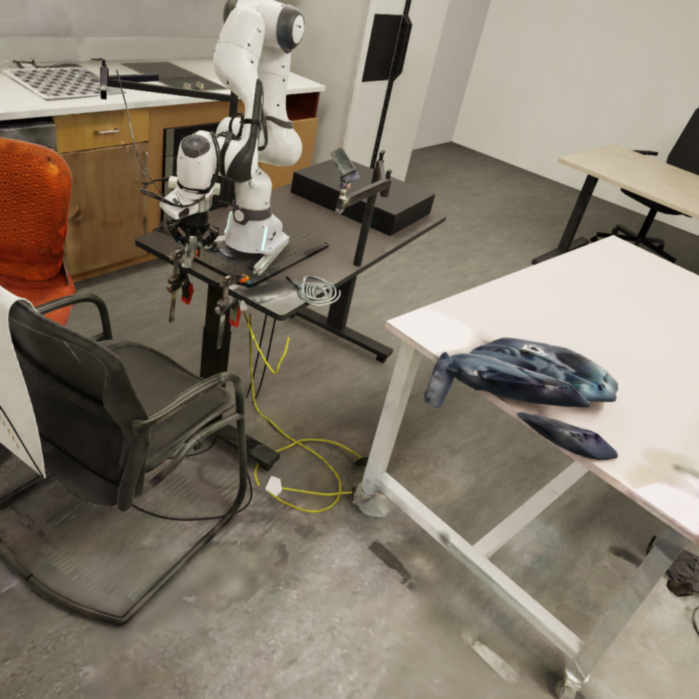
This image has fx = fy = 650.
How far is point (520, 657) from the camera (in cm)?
198.1
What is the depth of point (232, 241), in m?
2.06
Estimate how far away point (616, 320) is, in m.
2.18
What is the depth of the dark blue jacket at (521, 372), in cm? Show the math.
True span ≈ 46.6 cm
Edge pixels: (432, 372), (608, 372)
Span in pixels = 608 − 432 = 176 px
Depth = focal length × true span ÷ span in pixels = 650 × 46.6 ÷ 176 = 172.1 cm
